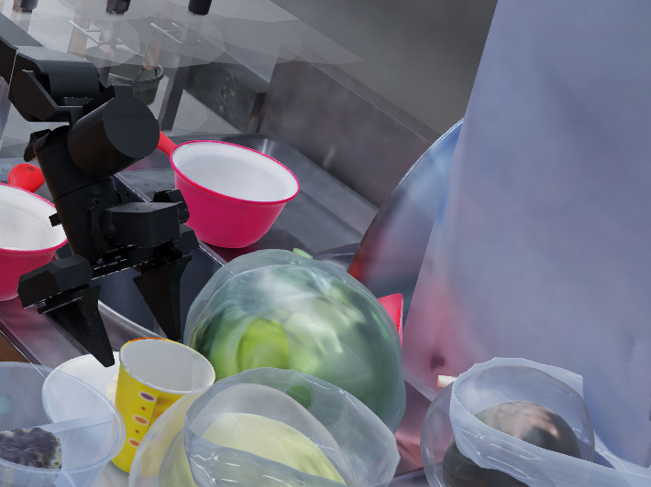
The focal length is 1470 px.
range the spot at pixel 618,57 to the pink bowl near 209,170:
0.88 metres.
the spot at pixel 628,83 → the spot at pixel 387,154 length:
0.90 metres.
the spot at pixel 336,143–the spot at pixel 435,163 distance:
0.73 metres.
